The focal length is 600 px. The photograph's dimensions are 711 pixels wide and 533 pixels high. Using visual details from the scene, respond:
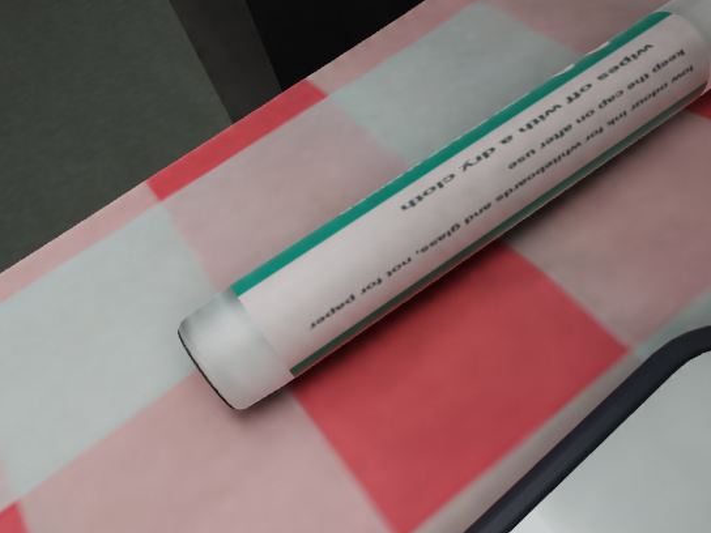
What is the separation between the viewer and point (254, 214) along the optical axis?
112 millimetres

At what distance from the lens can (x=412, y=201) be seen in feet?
0.28

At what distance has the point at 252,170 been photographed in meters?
0.12

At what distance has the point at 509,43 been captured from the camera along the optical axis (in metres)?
0.12

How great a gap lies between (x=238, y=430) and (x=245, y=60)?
0.29 m

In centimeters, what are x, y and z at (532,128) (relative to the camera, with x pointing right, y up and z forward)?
(2.7, 2.0, 8.8)

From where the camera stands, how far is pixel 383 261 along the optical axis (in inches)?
3.25

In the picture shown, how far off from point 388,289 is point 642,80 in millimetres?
51

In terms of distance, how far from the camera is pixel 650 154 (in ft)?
0.31

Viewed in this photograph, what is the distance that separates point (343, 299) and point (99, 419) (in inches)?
1.73

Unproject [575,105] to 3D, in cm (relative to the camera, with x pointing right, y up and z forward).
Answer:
(3.3, 2.4, 8.9)

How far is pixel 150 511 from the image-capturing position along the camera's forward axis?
8.2 cm

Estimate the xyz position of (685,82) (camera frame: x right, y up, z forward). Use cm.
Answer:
(5.3, 2.9, 9.3)

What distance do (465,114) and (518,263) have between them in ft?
0.12

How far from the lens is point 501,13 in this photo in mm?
130

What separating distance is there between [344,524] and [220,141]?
0.276 feet

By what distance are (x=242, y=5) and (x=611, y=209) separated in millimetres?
240

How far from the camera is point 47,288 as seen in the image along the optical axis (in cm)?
11.5
